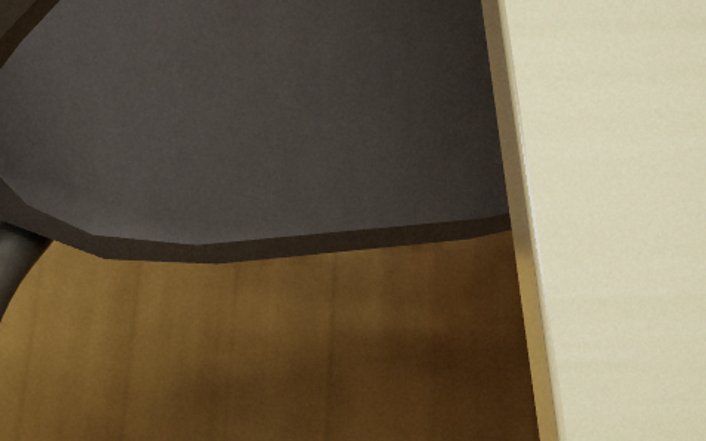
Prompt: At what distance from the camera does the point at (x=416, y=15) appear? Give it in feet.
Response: 3.7 feet

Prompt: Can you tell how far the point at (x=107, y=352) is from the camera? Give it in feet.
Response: 5.0 feet

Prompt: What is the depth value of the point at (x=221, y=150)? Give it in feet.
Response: 3.5 feet

